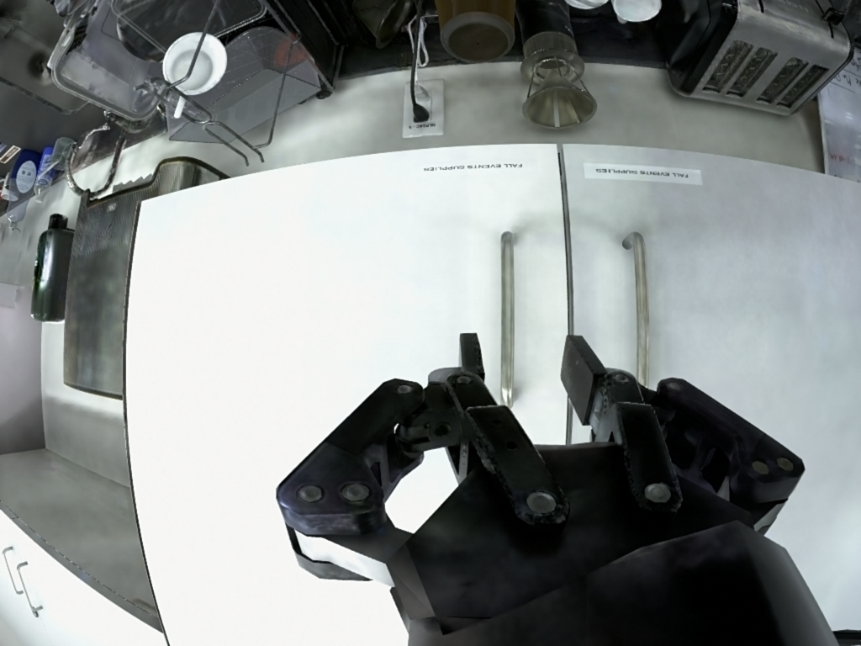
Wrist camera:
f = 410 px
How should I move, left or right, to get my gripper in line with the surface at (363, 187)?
Left.
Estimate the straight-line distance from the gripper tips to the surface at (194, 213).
30.9 cm.
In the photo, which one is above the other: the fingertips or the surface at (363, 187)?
The surface at (363, 187).
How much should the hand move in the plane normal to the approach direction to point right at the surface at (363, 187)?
9.2 cm left / 6.2 cm up.
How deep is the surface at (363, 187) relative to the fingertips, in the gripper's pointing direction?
14.2 cm.
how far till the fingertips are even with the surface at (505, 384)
4.2 cm.
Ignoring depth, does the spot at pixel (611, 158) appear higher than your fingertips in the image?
Yes.
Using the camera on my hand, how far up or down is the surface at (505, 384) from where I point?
4.0 cm down.
